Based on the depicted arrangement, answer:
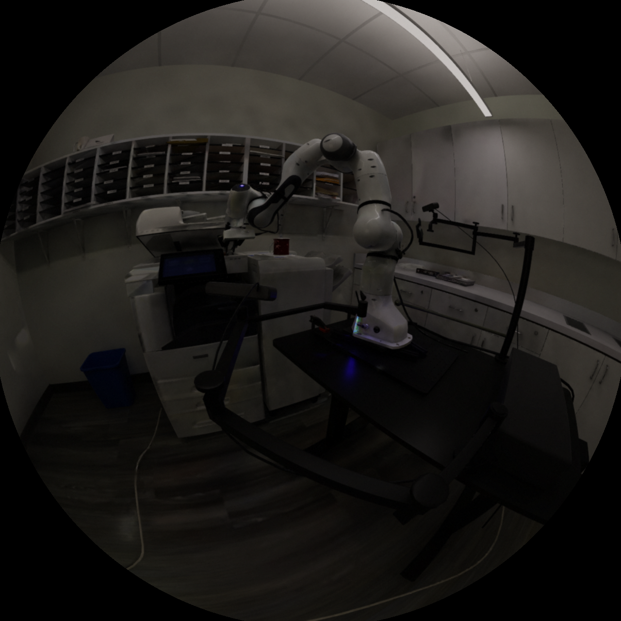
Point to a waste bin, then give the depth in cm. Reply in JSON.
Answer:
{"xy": [114, 367], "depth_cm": 100.8}

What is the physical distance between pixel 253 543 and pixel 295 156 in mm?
1541

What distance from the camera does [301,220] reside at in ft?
5.73

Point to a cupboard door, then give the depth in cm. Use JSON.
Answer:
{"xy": [489, 170], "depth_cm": 97.4}

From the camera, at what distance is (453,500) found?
0.63m

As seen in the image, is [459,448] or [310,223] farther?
[310,223]

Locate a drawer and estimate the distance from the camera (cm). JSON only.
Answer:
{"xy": [534, 340], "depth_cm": 77.5}

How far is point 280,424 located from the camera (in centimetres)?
125.4

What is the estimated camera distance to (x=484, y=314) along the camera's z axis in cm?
107.7

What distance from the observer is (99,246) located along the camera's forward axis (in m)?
0.99

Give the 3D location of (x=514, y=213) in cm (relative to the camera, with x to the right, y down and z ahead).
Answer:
(139.3, -66.4, 92.1)

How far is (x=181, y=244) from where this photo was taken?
3.397 ft

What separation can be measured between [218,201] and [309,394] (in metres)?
1.48

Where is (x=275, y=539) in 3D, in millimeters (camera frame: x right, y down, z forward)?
(-146, 968, 549)

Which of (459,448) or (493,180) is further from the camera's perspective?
(493,180)

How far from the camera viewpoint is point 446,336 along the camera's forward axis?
53.31 inches

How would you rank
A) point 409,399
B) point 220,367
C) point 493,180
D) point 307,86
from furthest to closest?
point 307,86 > point 493,180 > point 409,399 > point 220,367

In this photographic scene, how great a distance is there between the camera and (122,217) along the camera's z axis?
1.04 metres

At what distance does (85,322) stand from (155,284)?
45.04 inches

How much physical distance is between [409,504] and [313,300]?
1.02m
